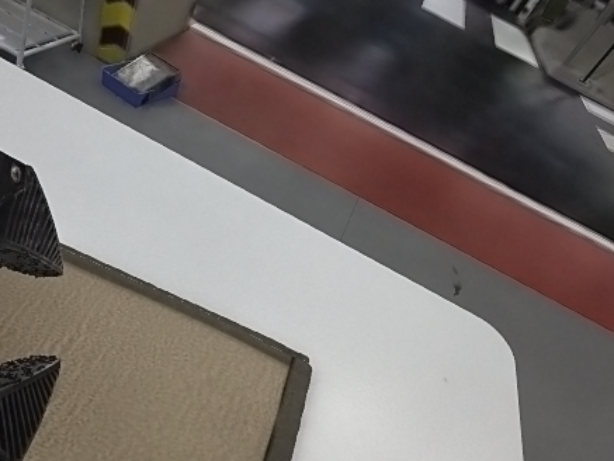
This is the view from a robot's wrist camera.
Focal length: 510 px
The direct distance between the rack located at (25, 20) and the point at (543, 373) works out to 7.3 ft.
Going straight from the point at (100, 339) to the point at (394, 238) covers 6.1 ft.
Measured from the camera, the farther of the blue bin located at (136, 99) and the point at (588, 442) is the blue bin located at (136, 99).
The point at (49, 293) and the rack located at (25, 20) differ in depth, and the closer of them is the point at (49, 293).
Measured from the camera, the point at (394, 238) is 6.9 ft away.
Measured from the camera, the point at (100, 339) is 1.0 ft away.
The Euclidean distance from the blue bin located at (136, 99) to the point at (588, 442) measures 6.6 ft.
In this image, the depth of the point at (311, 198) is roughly 6.8 ft.
